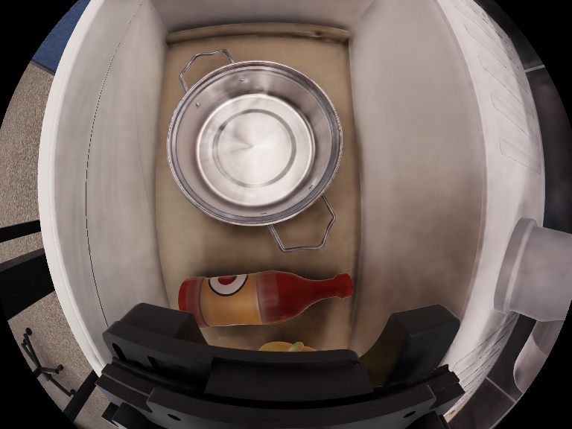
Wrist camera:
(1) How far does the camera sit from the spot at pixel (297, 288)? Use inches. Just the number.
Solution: 4.4
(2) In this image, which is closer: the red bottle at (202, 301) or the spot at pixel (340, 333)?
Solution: red bottle at (202, 301)
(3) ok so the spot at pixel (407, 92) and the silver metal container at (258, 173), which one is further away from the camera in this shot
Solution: silver metal container at (258, 173)
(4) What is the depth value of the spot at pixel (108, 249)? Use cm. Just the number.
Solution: 7.1
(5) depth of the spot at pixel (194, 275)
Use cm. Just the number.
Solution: 12.9
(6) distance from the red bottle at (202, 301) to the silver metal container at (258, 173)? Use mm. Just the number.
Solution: 85
